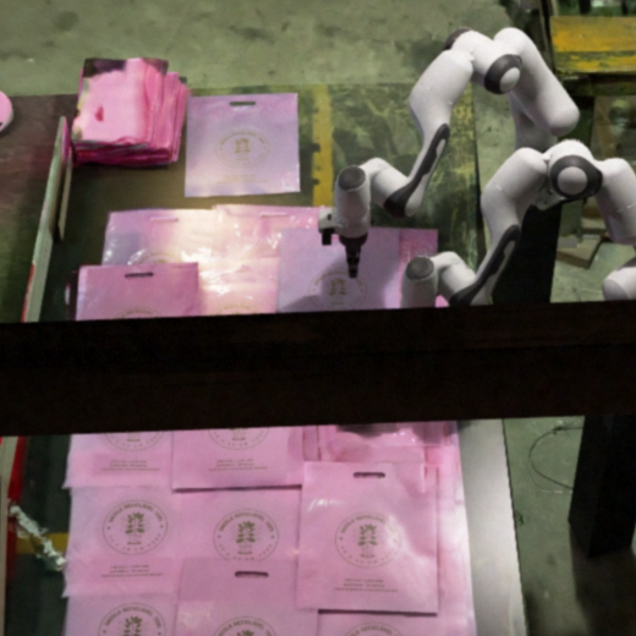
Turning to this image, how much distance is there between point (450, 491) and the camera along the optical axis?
13.443 feet

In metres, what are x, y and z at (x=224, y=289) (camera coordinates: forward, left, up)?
(4.526, 0.251, 0.077)

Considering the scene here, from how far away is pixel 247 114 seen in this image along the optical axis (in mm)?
4960

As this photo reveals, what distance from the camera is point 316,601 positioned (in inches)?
153.51

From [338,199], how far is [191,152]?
855mm

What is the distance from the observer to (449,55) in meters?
4.114

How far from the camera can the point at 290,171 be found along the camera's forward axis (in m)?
4.800

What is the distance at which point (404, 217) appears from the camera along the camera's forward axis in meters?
4.154

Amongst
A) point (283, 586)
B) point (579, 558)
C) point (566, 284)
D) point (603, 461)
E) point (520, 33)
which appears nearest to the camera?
point (283, 586)

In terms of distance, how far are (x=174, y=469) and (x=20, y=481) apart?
381 millimetres

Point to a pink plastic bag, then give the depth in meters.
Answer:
(361, 560), 3.962 meters

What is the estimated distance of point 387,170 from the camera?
416.6 centimetres

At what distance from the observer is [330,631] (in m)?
3.858

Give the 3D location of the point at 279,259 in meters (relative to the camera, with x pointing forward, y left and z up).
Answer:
(4.582, 0.104, 0.157)

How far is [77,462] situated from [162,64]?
135.1 centimetres

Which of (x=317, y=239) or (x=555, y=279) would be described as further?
(x=555, y=279)

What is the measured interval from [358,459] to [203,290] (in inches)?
27.09

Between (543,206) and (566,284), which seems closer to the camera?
(543,206)

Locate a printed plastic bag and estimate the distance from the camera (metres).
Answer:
(220,157), 4.849 metres
